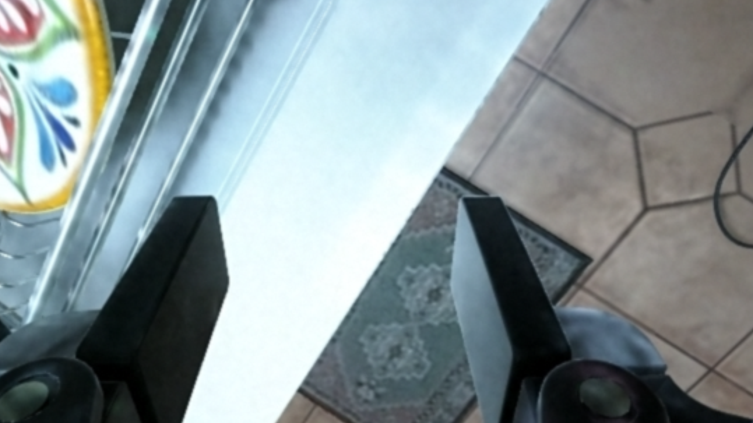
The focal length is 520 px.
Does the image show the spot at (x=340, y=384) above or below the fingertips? Below.
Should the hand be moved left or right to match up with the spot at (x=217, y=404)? Left.
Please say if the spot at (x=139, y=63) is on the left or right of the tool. Left.
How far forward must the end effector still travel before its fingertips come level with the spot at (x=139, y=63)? 8.3 cm.
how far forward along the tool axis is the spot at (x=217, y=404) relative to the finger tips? 16.2 cm.
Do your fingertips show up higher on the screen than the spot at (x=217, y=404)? Yes.
